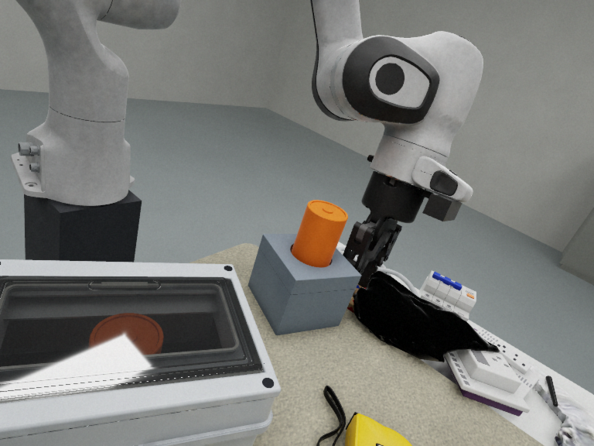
Determine whether the point at 244,417 or the orange cylinder at 317,219 is closer to the camera.
=> Comparing the point at 244,417 with the orange cylinder at 317,219, the nearer to the camera is the point at 244,417.
How far from the camera would you say the grey block at 322,303 is, in cm? No need to be exact.
=> Looking through the camera, the grey block at 322,303 is about 45 cm away.
From the camera, how far is the point at 336,222, in cm? No need to be exact.
=> From the lens, the point at 336,222 is about 42 cm away.
Estimate how far from the lens the black bag at 374,312 is. In cm, please. No need to be exact.
=> The black bag at 374,312 appears at a camera distance of 48 cm.
Could you check which is nearer to the camera, the point at 375,199 or the point at 380,403?
=> Of the point at 375,199 and the point at 380,403, nearest the camera position is the point at 380,403.
Distance between the orange cylinder at 317,219 and the black bag at 374,312 please
In cm, please. No need to be exact.
=> In the real scene, the orange cylinder at 317,219 and the black bag at 374,312 are separated by 15 cm, point to point.
The grey block at 322,303 from the point at 384,374, distance, in cm? No need to be exact.
=> The vector from the grey block at 322,303 to the point at 384,374 has a length of 10 cm.
